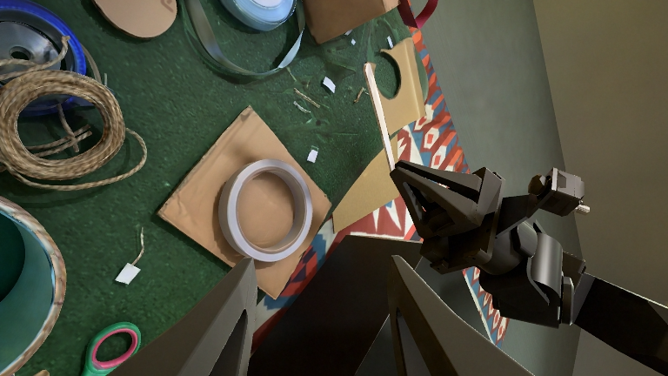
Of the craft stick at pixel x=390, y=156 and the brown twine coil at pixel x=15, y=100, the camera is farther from the craft stick.
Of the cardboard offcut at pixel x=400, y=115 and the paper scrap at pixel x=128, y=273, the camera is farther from the cardboard offcut.
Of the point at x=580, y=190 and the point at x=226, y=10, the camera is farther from the point at x=226, y=10.
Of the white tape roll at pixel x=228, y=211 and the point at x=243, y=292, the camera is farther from the white tape roll at pixel x=228, y=211.
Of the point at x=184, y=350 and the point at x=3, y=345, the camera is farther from the point at x=3, y=345.
